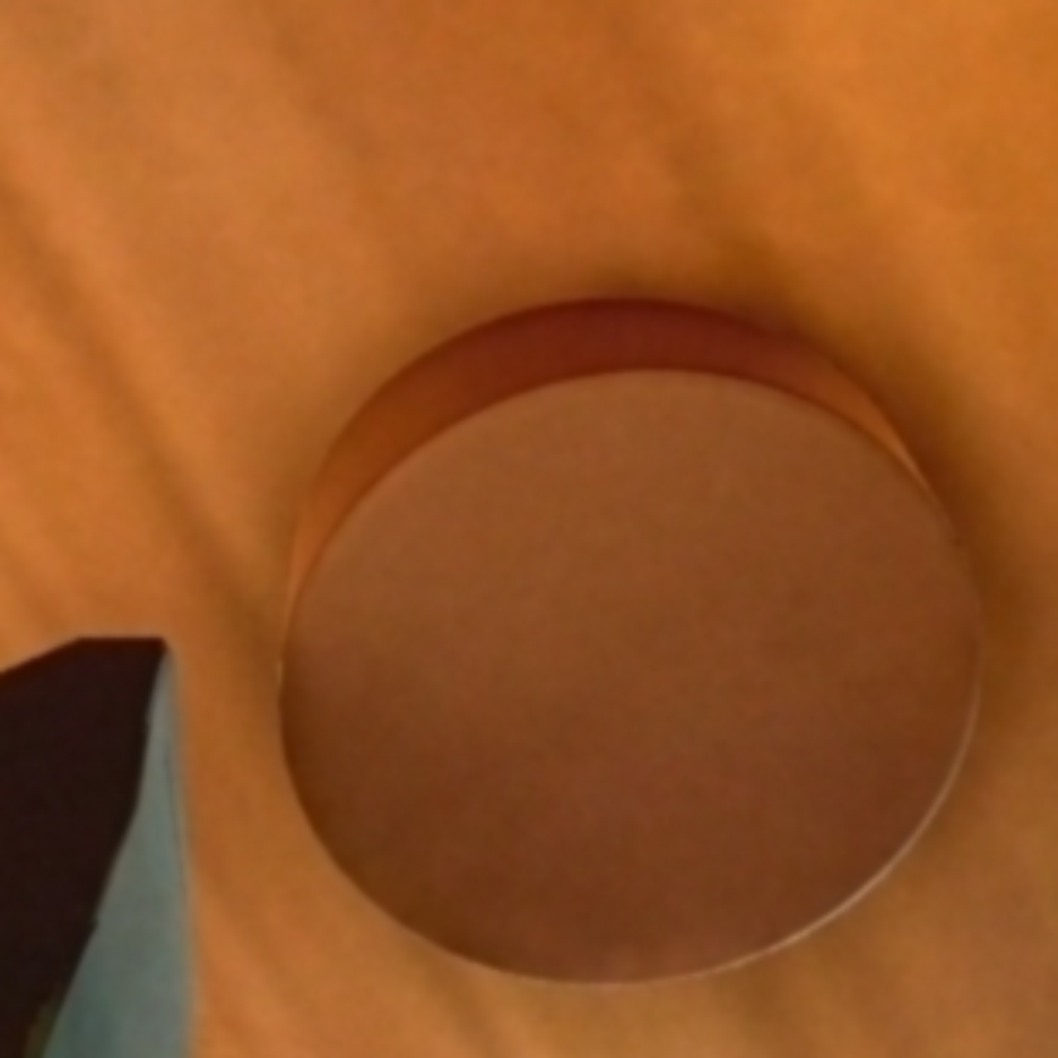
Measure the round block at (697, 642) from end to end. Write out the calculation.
Physical span ≈ 4.0 cm
Opposite edges: (282, 642), (982, 642)
Span in the image = 982 - 282 = 700 px
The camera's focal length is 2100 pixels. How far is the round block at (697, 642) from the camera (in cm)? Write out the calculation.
Depth = focal length · physical span / span in the image = 2100 · 4.0 / 700 = 12.0 cm
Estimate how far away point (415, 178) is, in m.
0.119
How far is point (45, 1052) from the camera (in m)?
0.084
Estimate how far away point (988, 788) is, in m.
0.145
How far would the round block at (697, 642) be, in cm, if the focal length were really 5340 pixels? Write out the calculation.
Depth = focal length · physical span / span in the image = 5340 · 4.0 / 700 = 30.5 cm
